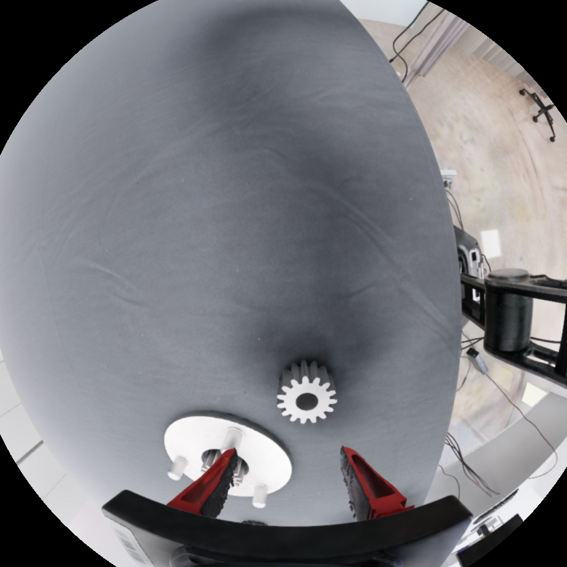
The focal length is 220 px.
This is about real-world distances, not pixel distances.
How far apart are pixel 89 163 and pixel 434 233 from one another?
34.2cm

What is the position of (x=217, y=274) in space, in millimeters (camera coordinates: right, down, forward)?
(-48, -6, 157)

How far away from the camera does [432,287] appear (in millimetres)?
150

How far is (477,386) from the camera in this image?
3.489 ft

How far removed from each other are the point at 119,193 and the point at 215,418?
0.22m

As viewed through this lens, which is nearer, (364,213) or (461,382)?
(364,213)

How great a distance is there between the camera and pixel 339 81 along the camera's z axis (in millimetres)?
135

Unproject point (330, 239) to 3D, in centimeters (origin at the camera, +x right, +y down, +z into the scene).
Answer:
(3.2, -3.0, 15.1)

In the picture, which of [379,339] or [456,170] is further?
[456,170]

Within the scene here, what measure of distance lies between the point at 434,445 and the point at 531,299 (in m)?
0.36

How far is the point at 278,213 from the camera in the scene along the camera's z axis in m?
0.15

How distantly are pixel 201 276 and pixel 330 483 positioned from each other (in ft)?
0.84

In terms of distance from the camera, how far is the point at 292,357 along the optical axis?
0.527 ft

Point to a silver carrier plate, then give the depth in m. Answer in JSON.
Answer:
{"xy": [238, 431], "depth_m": 0.161}

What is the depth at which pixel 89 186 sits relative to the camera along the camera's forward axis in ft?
0.51

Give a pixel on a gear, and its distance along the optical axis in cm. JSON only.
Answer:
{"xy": [317, 385], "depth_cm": 13.5}

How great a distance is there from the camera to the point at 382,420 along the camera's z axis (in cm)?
16.4

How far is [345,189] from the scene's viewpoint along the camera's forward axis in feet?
0.48

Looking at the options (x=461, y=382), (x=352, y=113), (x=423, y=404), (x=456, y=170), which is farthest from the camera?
(x=461, y=382)
